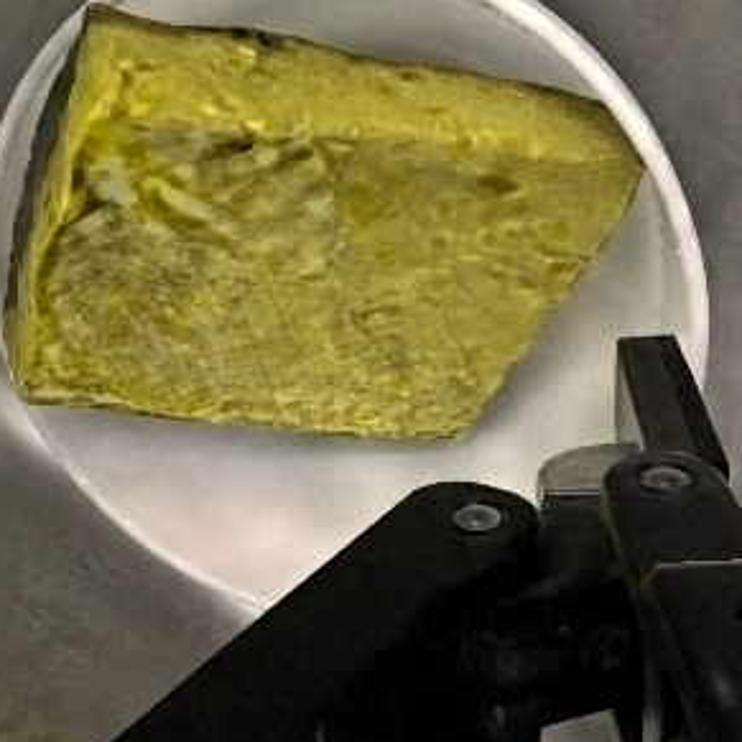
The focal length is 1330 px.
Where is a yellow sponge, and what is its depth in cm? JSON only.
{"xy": [233, 149], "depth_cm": 17.6}
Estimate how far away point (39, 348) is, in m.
0.204
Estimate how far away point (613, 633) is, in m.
0.130
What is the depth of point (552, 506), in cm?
13.5
